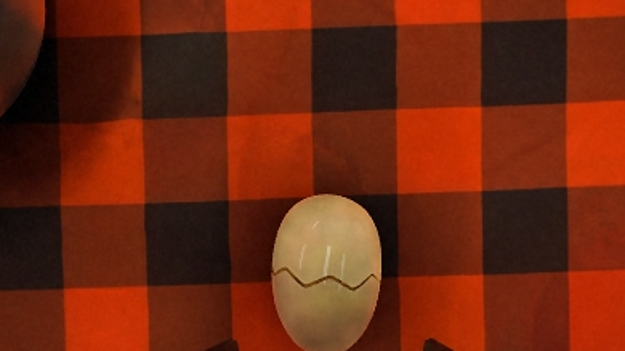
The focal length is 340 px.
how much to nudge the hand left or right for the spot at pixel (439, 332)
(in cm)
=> Probably 5 cm to the right.
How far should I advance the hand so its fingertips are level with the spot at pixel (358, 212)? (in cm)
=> That'd be 4 cm.
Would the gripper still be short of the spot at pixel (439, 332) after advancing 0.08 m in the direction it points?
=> Nope
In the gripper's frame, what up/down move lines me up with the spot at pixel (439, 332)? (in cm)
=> You'd move 4 cm down.
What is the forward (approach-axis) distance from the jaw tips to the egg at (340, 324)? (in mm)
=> Close to 9 mm.
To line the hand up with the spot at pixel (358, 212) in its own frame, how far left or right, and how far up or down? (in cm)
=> You'd move 1 cm to the right and 3 cm up.
